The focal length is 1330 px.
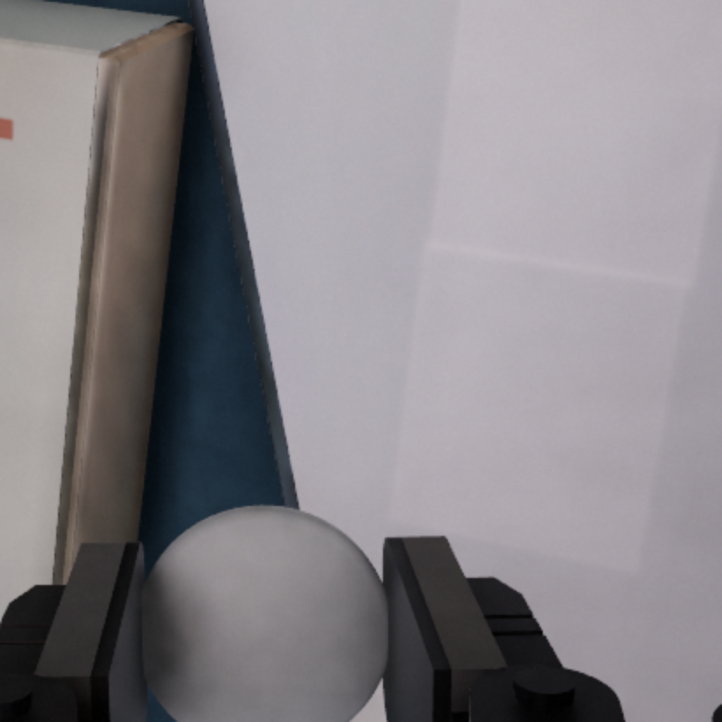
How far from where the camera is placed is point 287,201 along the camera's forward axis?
0.247m

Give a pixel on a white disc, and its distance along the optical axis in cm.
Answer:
(255, 603), 14.7 cm

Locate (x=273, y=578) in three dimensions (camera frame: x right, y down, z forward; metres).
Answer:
(-0.010, 0.024, 0.147)

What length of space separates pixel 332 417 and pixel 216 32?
7.6 cm

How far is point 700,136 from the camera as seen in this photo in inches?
8.95

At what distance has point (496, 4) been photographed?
23.0cm

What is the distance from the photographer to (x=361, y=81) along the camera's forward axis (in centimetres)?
23.9

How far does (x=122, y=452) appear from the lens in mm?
253

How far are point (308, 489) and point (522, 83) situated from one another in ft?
0.286

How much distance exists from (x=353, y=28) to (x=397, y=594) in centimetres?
12.7

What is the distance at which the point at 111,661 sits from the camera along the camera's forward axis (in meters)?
0.118

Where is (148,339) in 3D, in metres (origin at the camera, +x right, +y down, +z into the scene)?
(-0.041, -0.004, 0.256)

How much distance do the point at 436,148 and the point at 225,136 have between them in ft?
0.132

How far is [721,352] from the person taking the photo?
9.24 inches

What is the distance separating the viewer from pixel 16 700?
105mm

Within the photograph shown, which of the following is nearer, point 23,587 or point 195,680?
point 195,680

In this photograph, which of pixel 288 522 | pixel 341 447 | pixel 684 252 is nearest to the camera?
pixel 288 522

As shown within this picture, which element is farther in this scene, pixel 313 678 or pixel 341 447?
pixel 341 447
